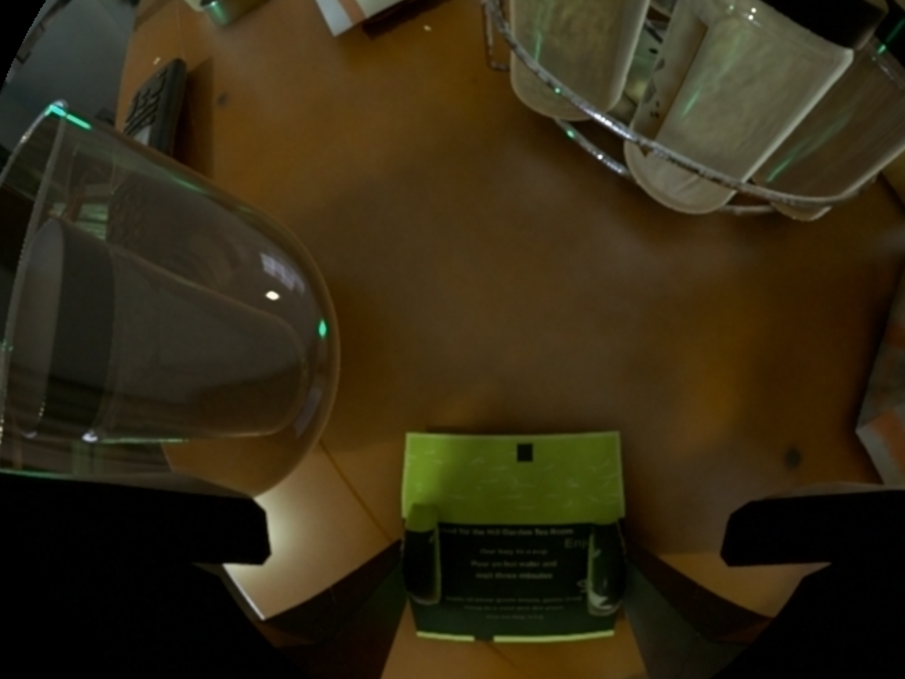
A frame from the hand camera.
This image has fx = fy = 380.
Operator: What up/down adjustment of the end effector, in its own frame, centers it on the wire spice rack at (644,61), in m?
Robot: Up 0.186 m
Operator: What up/down adjustment of the end effector, in its own frame, centers it on the small round metal container at (230,0), in m?
Robot: Up 0.293 m
Operator: Give the depth of the wire spice rack at (644,61) relative to the camera. I need it in m.
Robot: Approx. 0.144 m
Operator: What forward advance puts the fingertips level with the small round metal container at (230,0), in m?
Robot: Approx. 0.074 m
Operator: With respect to the gripper, is the wire spice rack at (644,61) located on the left or on the right?
Robot: Right
Operator: How big is the sideways gap from the hand to the small round metal container at (230,0), and which way, in m?
Robot: Left 0.205 m
